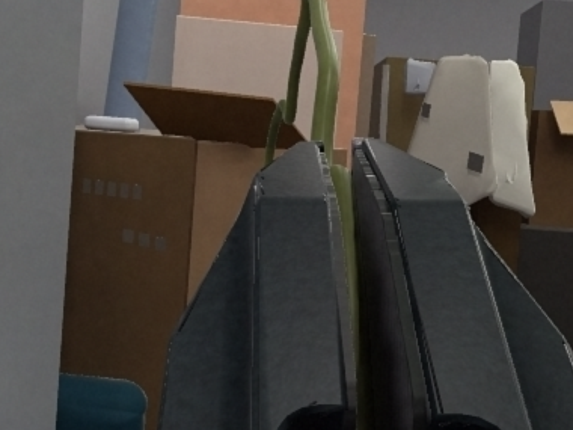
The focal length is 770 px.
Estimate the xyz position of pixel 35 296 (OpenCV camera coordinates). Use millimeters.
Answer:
(-303, 98, 938)

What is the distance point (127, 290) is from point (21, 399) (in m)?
0.205

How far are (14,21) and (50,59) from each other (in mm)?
60

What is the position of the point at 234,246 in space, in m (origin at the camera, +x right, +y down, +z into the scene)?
(-0.005, 0.003, 0.082)

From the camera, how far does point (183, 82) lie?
5.590ft

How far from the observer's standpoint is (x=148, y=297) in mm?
1090

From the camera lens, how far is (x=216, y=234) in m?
1.137

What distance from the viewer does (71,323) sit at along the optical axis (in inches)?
42.25

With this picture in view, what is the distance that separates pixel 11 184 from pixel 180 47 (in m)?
0.870

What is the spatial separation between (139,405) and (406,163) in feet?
3.174

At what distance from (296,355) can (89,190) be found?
40.50 inches

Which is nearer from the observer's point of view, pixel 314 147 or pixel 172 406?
pixel 172 406

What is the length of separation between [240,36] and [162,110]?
0.690 metres

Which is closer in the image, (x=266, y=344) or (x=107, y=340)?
(x=266, y=344)

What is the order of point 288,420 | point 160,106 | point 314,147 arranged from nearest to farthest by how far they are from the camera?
point 288,420, point 314,147, point 160,106

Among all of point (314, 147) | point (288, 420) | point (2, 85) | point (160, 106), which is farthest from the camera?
point (160, 106)

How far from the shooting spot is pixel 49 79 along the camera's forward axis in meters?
0.906

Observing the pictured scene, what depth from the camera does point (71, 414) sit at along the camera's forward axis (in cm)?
98.6

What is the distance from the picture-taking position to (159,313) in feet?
3.597

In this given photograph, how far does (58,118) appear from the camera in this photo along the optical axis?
92.2 centimetres

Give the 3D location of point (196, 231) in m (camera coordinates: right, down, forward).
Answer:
(-0.129, 0.023, 1.114)

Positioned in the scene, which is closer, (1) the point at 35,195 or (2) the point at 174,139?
(1) the point at 35,195

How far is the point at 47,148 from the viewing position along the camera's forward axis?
91.9 cm
